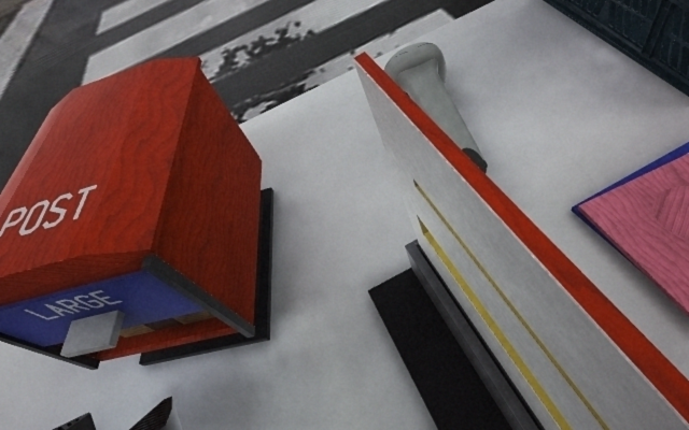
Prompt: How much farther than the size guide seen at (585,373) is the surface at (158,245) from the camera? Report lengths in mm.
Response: 116 millimeters

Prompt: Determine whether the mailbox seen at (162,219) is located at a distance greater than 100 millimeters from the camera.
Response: yes

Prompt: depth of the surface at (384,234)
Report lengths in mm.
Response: 364 millimeters

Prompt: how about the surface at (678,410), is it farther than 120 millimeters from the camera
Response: no

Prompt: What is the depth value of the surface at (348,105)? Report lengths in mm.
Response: 492 millimeters

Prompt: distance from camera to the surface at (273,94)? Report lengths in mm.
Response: 1977 millimeters

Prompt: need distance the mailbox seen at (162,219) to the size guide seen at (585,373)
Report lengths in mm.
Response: 206 millimeters

